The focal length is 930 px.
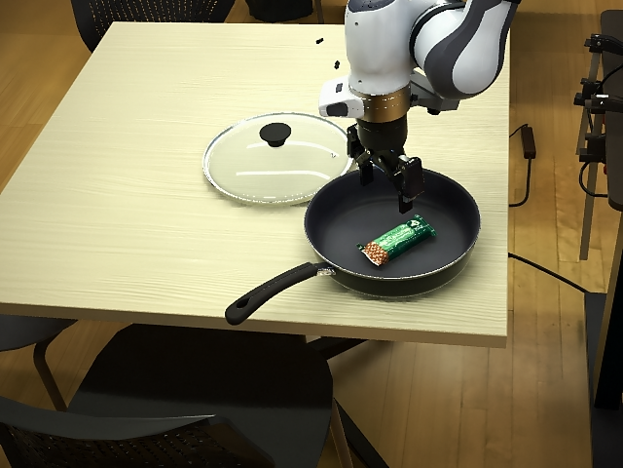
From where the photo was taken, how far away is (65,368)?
228.8cm

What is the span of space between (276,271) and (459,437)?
0.805 meters

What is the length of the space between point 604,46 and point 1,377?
1586mm

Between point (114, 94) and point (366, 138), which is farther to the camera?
point (114, 94)

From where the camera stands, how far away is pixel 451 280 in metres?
1.416

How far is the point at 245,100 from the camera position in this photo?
6.100ft

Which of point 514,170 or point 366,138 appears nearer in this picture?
point 366,138

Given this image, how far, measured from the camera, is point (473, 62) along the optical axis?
116.7 cm

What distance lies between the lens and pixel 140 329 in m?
1.728

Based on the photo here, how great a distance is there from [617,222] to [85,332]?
4.836 feet

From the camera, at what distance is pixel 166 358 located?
5.537ft

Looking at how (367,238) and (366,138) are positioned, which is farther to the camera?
(367,238)

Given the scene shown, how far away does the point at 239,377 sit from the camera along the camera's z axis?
1645mm

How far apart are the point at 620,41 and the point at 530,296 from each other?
925 mm

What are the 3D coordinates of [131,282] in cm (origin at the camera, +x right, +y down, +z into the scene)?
(-28.7, 7.7, 148.1)

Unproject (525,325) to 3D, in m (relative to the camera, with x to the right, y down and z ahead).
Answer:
(0.532, 0.227, 2.308)

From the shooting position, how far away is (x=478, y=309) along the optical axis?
1.381 meters
